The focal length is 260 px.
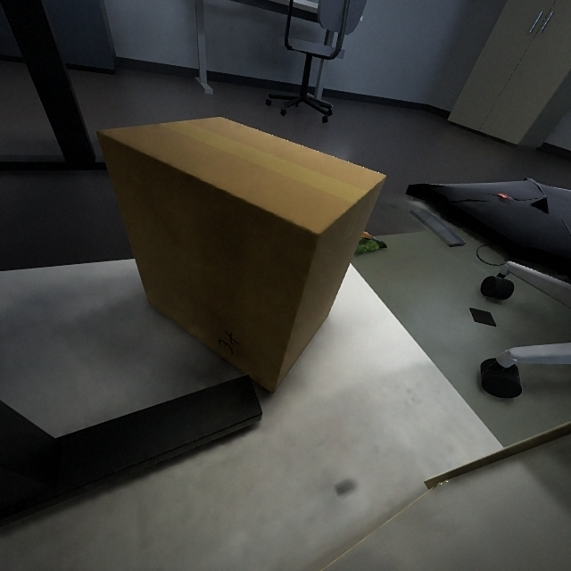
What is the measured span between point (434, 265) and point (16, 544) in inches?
40.53

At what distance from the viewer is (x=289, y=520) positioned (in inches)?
13.26

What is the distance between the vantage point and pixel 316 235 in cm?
23.2

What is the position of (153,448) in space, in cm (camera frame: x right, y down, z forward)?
(-17.4, 21.4, 33.7)

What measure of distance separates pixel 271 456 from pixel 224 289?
0.260 m

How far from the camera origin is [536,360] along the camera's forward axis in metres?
0.471

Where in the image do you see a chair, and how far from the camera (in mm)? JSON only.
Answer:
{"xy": [499, 382], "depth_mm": 494}

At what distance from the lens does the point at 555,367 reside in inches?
23.75

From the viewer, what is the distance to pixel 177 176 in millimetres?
290

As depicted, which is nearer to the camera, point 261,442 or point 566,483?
point 566,483

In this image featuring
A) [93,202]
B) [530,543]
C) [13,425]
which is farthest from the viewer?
[93,202]

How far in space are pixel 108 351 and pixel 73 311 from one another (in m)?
0.131

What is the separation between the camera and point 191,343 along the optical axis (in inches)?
19.73

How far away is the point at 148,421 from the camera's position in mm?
359

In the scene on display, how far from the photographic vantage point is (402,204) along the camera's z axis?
117.5cm

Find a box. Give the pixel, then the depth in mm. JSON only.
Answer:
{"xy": [229, 271], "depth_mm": 331}

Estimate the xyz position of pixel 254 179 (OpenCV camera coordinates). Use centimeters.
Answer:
(-3.5, -12.1, 29.5)

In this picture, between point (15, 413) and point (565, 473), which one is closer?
point (565, 473)

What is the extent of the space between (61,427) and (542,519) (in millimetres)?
519
